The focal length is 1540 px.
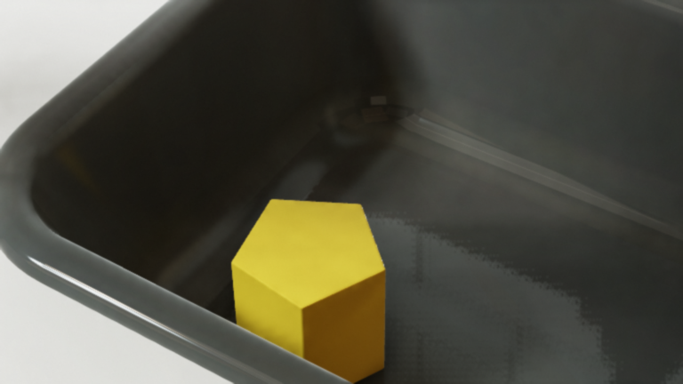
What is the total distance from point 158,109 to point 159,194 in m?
0.03

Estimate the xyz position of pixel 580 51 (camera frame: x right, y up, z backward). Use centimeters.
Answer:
(6.9, 4.1, -44.7)

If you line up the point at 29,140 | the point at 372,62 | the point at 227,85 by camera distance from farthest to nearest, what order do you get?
the point at 372,62 → the point at 227,85 → the point at 29,140

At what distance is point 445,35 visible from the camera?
471 millimetres

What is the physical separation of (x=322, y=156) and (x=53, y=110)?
0.352 feet

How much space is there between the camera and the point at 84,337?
348mm

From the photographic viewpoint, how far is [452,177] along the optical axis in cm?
47.4

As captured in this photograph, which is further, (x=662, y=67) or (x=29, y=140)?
(x=662, y=67)

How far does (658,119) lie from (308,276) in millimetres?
121

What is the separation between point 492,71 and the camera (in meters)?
0.47

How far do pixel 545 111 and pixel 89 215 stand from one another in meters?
0.14

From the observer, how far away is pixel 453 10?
0.47m

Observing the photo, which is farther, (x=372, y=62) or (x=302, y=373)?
(x=372, y=62)

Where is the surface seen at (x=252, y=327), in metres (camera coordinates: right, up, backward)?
(-0.024, -0.036, -0.406)

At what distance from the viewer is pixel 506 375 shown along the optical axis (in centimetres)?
41.8

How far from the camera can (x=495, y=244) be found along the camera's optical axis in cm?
45.3

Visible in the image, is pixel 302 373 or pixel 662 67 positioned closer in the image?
pixel 302 373

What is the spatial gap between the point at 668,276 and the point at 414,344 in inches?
3.07

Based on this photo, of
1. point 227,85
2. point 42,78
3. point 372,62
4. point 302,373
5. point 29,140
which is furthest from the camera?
point 372,62

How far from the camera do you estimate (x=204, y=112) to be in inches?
17.31

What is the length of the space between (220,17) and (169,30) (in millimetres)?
20

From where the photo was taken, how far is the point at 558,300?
43.7 cm

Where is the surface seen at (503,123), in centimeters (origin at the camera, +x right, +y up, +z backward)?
(5.0, 2.1, -47.4)
